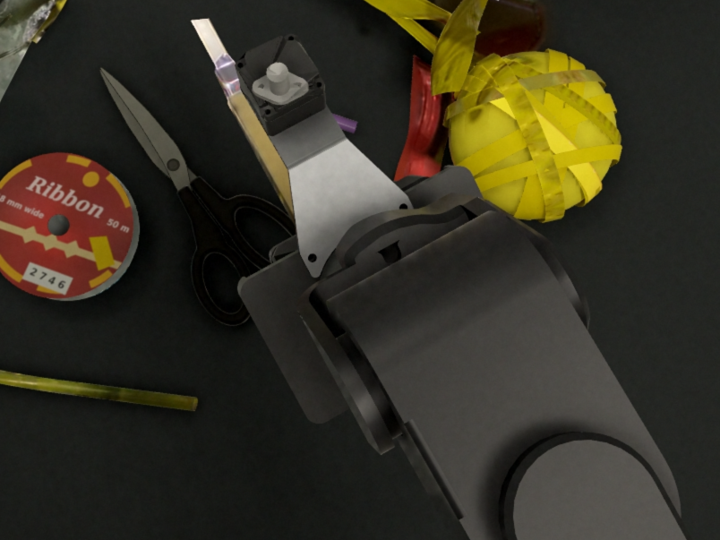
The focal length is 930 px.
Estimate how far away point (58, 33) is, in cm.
54.2
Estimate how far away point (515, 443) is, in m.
0.25
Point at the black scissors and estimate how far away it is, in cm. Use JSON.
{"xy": [200, 221], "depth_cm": 51.7}
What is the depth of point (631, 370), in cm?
51.7
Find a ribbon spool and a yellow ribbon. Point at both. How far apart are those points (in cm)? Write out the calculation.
Ribbon spool: at (60, 243), depth ≈ 49.1 cm
Yellow ribbon: at (432, 42), depth ≈ 50.7 cm
Difference in the image plane ≈ 22.8 cm
Depth difference = 50.7 - 49.1 = 1.6 cm
Straight-line distance = √(difference in the image plane² + depth difference²) = √(22.8² + 1.6²) = 22.9 cm
